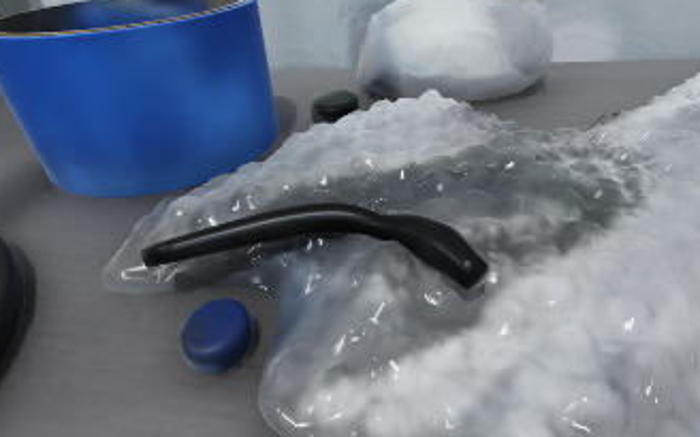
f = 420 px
Question: Let me know the depth of the black curved rod at pixel (438, 256). In inches, please. Just the number.
Answer: 3

Question: What's the range from the camera to the bubble wrap at pixel (378, 359), in inches? Just the number.
Answer: 2

Question: What is the depth value of pixel (634, 165), in inches? Just the number.
Answer: 4

Question: Tell me the distance from the viewpoint to pixel (105, 146). In inches, please. Just the number.
Answer: 4

Question: For this image, is the camera closer to the blue cap at pixel (214, 337) or not, when compared with pixel (316, 56)? Answer yes or no.
Answer: Yes

Question: Find the distance between the white lumpy ball at pixel (427, 54) and the bubble wrap at pixel (378, 359). In inches, please. Just the number.
Answer: 5

Question: How far away does the white lumpy ball at pixel (427, 54) sit from the point where this was shot, in inches? Just the number.
Answer: 6

Question: Pixel (455, 201) — depth, in inches? Just the number.
Answer: 3

